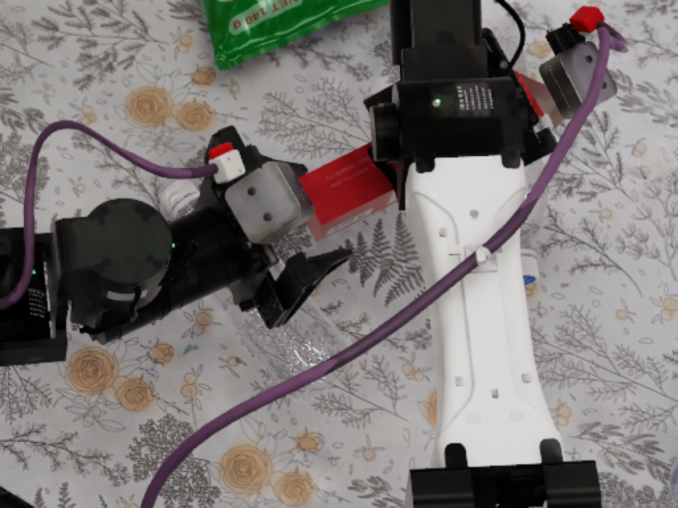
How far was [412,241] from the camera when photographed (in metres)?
1.194

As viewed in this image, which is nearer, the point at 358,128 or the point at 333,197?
the point at 333,197

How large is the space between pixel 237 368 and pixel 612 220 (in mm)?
339

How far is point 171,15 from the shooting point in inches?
49.75

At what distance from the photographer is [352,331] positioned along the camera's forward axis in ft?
3.819

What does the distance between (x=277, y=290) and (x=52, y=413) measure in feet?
0.828

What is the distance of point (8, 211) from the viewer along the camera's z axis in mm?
1192

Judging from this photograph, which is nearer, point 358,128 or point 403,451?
point 403,451

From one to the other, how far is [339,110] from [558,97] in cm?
31.7

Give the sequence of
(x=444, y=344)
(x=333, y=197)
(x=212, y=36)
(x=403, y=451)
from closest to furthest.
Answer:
(x=444, y=344), (x=333, y=197), (x=403, y=451), (x=212, y=36)

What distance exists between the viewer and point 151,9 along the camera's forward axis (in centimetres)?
126.5

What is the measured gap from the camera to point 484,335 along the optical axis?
0.723 m

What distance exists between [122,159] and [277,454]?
28.7 centimetres

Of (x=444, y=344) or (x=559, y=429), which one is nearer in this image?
(x=444, y=344)

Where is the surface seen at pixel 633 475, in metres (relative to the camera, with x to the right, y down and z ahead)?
(0.232, 0.175, 1.129)

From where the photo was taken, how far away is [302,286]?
948 millimetres

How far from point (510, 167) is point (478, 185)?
21mm

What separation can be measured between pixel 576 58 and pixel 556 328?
0.958 feet

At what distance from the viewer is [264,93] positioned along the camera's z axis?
123.9 cm

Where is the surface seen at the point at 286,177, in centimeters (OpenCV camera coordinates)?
(-3.3, -4.8, 90.5)

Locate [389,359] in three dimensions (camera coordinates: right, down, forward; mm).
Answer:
(41, 85, 1157)

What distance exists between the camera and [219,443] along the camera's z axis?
44.38 inches

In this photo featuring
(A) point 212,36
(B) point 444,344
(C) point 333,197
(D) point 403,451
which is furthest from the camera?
(A) point 212,36
